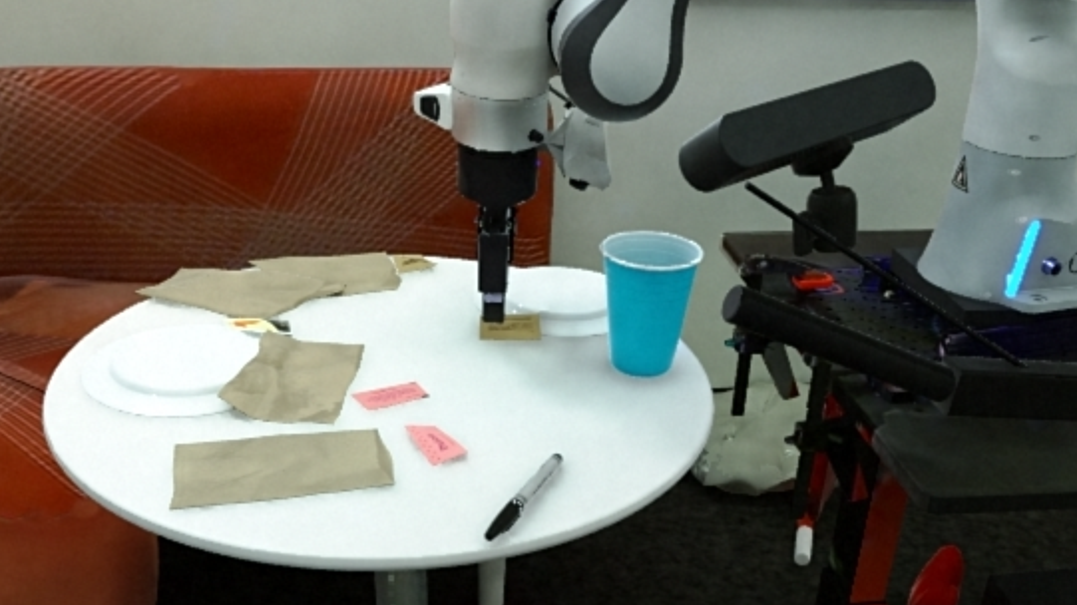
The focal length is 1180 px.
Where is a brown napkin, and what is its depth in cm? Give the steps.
Location: (311, 393)
Opposite edges: (239, 370), (348, 388)
Size in pixels = sqrt((348 - 239)^2 + (388 - 370)^2) = 110 px
True size: about 9.6 cm
Depth = focal length * true size / size in pixels = 1180 * 9.6 / 110 = 103.0 cm
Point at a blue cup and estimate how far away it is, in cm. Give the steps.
Location: (651, 279)
Opposite edges: (650, 231), (650, 375)
Size in pixels = 375 - 231 = 144 px
True size: about 14.0 cm
Depth = focal length * true size / size in pixels = 1180 * 14.0 / 144 = 114.7 cm
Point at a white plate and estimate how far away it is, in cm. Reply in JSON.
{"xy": [116, 379], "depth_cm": 104.7}
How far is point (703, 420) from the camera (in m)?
1.067
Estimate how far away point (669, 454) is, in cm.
101.1
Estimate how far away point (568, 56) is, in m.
0.946
